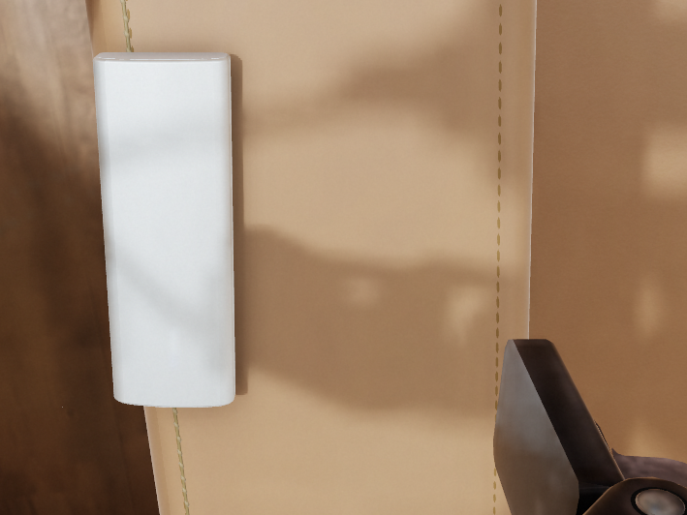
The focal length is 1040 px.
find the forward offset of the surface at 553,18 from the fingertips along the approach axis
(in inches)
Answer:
Approximately 12.9 in
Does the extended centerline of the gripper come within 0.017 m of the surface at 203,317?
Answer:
No
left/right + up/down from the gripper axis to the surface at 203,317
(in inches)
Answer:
0.2 in left / 1.4 in down
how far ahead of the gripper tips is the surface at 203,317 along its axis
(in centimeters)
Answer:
Approximately 8.7 cm
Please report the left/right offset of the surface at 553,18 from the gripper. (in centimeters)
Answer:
14.4 cm right
